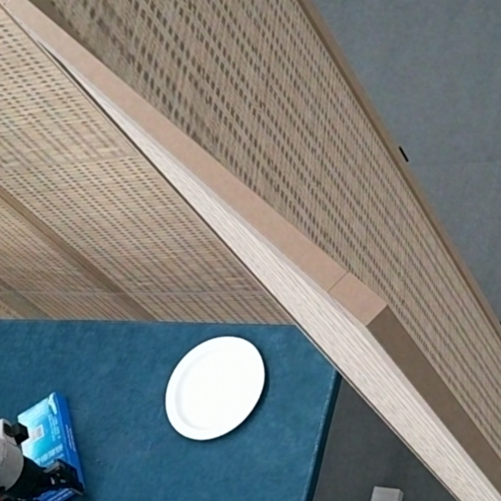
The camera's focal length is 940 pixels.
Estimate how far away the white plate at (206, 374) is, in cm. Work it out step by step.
Actual size ~ 20.6 cm
Edges: (174, 427), (254, 347)
Size in pixels = sqrt((254 - 174)**2 + (427 - 347)**2) = 113 px
Depth = focal length * actual size / size in pixels = 940 * 20.6 / 113 = 171.4 cm
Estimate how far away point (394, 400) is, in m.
0.792
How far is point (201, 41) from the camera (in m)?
1.039
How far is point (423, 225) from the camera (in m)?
1.712
